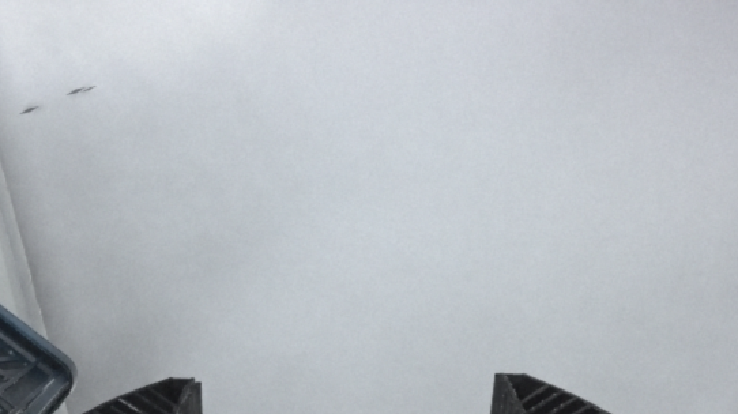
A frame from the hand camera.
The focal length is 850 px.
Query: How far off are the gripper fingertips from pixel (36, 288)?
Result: Roughly 39.2 cm
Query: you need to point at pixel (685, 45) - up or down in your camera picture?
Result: Up
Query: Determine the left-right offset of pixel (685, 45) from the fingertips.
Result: 19.9 cm to the right
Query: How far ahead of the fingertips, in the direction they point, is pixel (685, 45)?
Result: Roughly 30.1 cm
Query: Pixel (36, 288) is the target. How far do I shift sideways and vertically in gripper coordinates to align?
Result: 19.7 cm to the left, then 9.9 cm down
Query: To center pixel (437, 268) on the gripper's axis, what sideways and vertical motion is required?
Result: 6.1 cm to the right, then 6.7 cm down
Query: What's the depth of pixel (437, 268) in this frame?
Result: Roughly 50.2 cm
